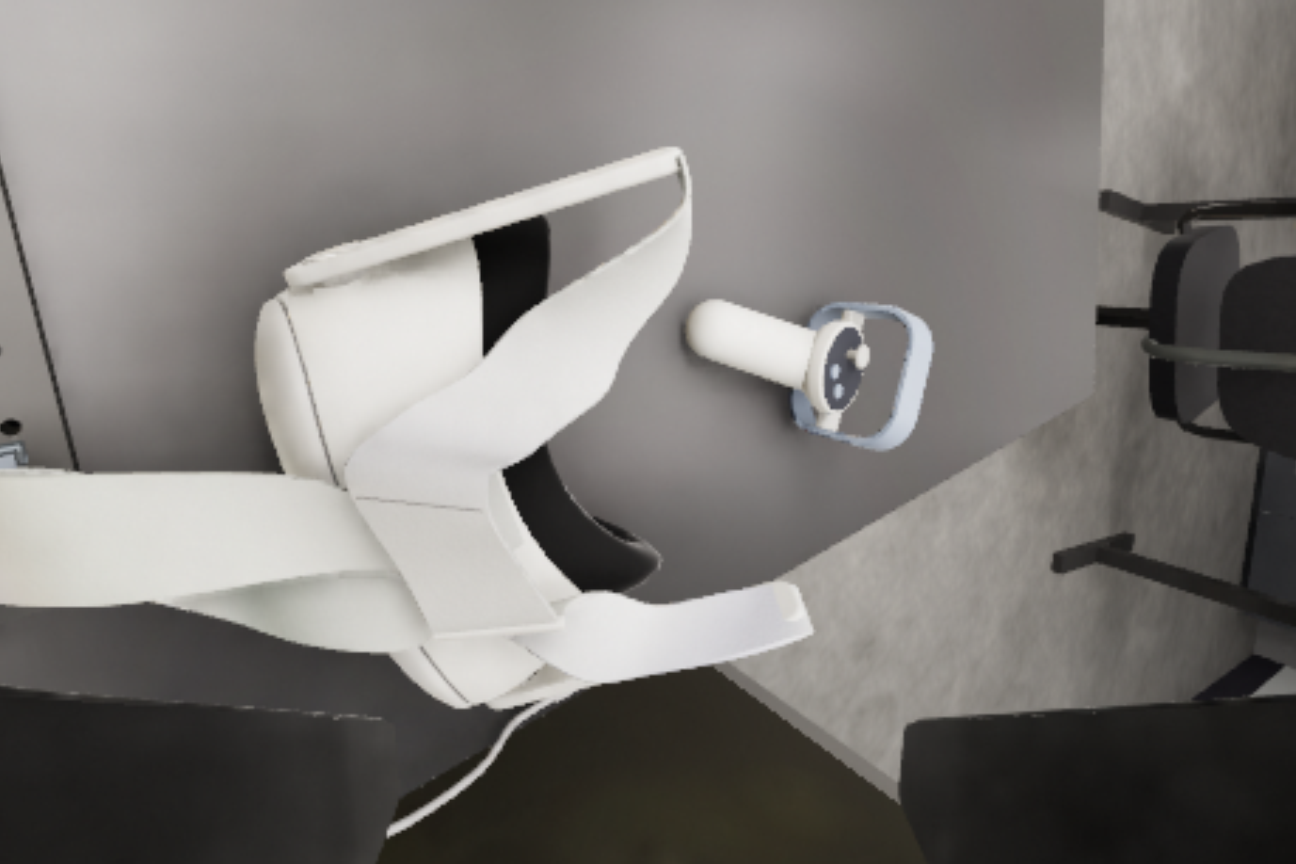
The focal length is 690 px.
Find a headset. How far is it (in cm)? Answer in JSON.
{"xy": [376, 410], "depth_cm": 21.6}
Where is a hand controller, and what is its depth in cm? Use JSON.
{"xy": [797, 362], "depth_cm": 39.0}
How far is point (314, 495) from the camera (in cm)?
20.3
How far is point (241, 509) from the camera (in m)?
0.196
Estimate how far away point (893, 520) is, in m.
1.886
